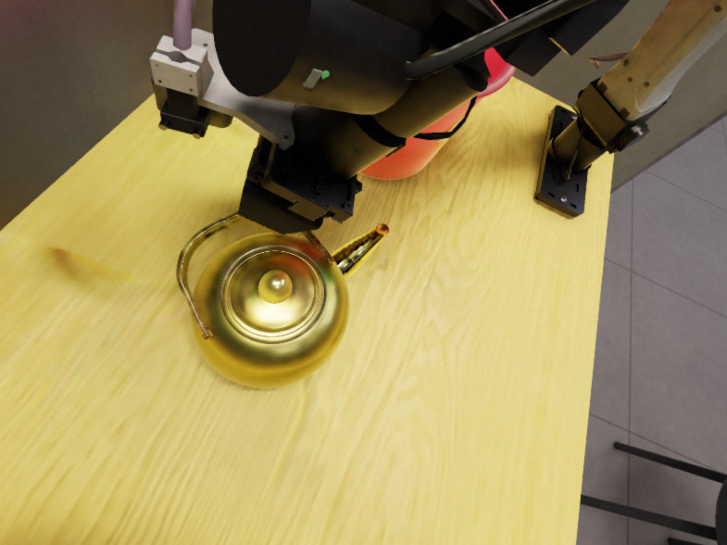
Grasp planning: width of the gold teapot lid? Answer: roughly 7.6 centimetres
